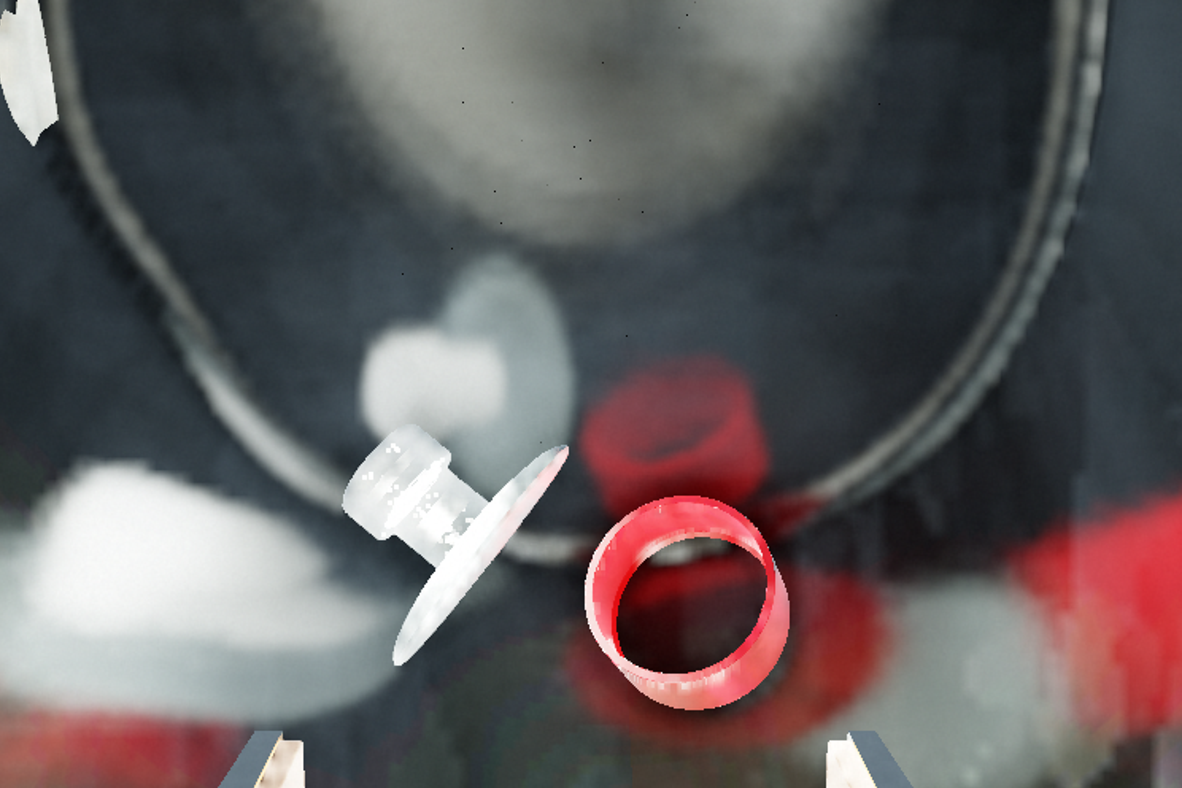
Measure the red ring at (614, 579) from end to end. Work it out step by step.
Actual size ≈ 5.6 cm
Edge pixels: (639, 506), (735, 700)
Size in the image = √((735 - 639)² + (700 - 506)²) = 216 px
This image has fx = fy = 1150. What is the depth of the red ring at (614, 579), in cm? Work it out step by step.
Depth = focal length · actual size / size in the image = 1150 · 5.6 / 216 = 29.8 cm
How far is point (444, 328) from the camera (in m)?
0.292
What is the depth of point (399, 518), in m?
0.291
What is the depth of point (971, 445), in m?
0.295
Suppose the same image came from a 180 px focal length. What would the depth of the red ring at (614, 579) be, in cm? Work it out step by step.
Depth = focal length · actual size / size in the image = 180 · 5.6 / 216 = 4.7 cm
